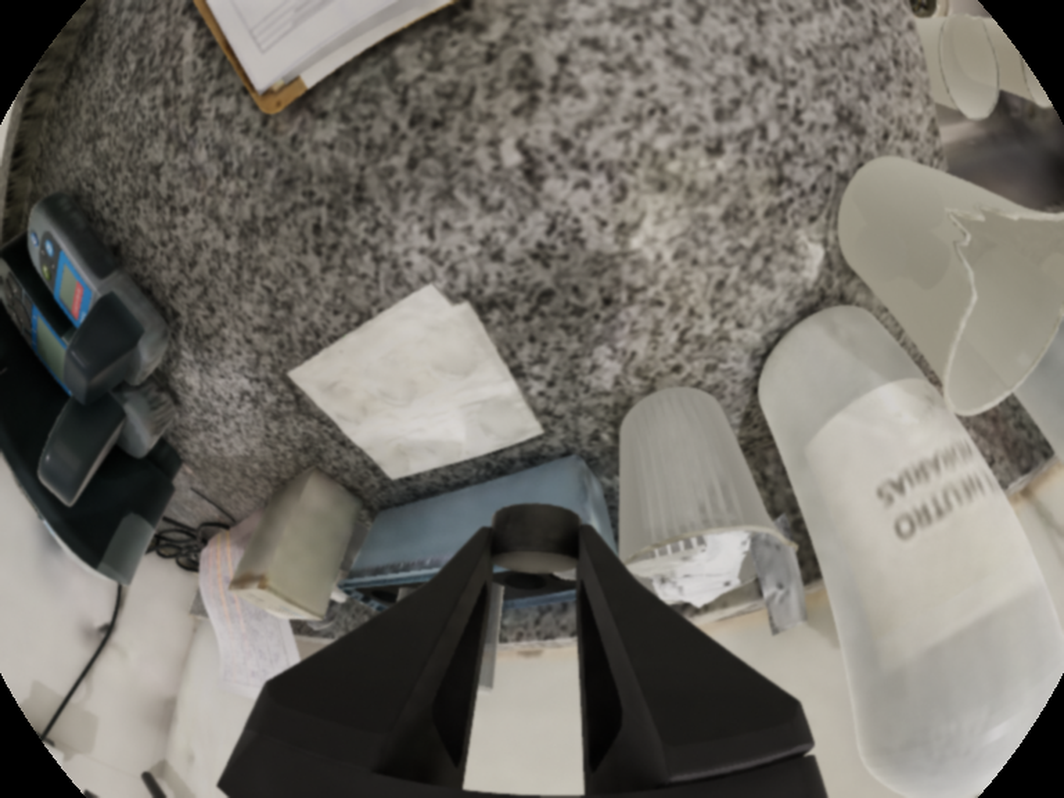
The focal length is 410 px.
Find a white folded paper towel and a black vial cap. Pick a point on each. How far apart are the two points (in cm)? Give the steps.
White folded paper towel: pixel (435, 362), depth ≈ 20.3 cm
Black vial cap: pixel (532, 538), depth ≈ 9.7 cm
Difference in the image plane ≈ 7.2 cm
Depth difference = 20.3 − 9.7 = 10.6 cm
Total distance = √(difference in the image plane² + depth difference²) = √(7.2² + 10.6²) = 12.8 cm
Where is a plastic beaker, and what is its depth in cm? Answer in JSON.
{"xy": [962, 283], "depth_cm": 6.9}
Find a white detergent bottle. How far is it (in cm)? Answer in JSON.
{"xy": [901, 471], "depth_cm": 9.8}
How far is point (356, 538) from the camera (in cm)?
31.8
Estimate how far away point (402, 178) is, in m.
0.14
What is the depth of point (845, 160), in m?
0.12
